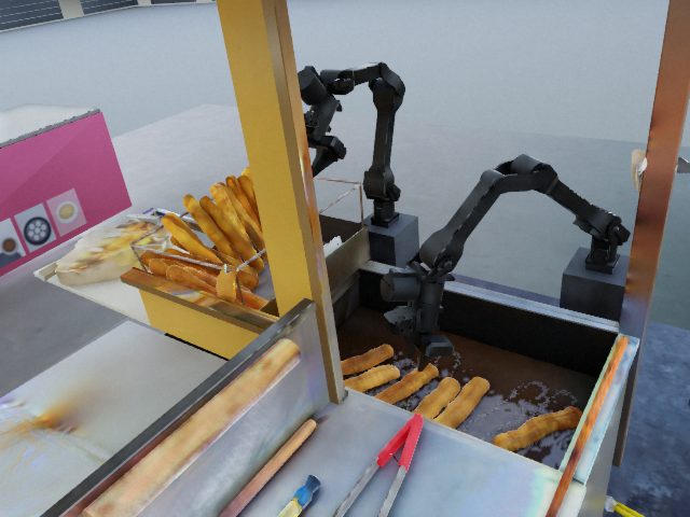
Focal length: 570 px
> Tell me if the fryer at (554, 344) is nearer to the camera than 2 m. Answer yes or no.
Yes
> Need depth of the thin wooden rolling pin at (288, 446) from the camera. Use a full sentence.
Looking through the camera, the thin wooden rolling pin at (288, 446) is about 0.978 m away.
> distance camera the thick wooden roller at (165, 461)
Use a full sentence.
From the lens, the thick wooden roller at (165, 461) is about 0.710 m away.
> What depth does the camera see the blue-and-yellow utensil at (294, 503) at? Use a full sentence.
The depth of the blue-and-yellow utensil at (294, 503) is 0.871 m.
